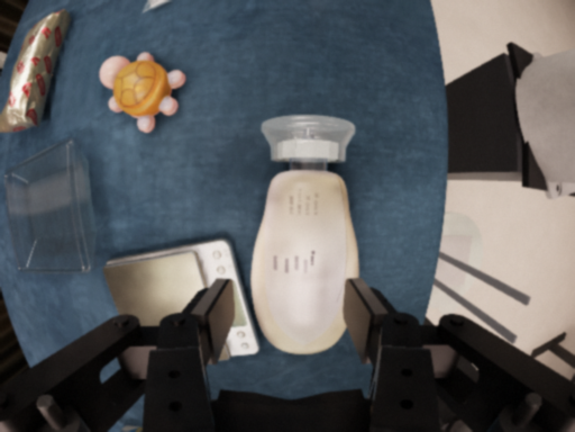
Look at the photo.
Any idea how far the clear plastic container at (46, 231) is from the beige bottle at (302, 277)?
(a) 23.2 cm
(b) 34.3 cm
(a) 23.2 cm

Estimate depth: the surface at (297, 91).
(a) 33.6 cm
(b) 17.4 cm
(b) 17.4 cm

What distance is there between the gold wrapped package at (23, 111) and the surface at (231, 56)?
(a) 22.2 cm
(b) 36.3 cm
(a) 22.2 cm

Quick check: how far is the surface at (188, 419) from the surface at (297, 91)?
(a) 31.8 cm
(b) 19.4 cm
(b) 19.4 cm

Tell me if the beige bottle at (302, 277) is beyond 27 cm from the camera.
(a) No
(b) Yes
(a) No

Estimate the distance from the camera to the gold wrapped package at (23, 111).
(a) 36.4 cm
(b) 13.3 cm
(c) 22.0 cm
(b) 13.3 cm

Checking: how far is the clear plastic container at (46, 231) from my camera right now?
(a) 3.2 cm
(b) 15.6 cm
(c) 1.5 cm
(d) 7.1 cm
(b) 15.6 cm

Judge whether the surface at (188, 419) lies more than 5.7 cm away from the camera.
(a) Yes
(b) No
(b) No

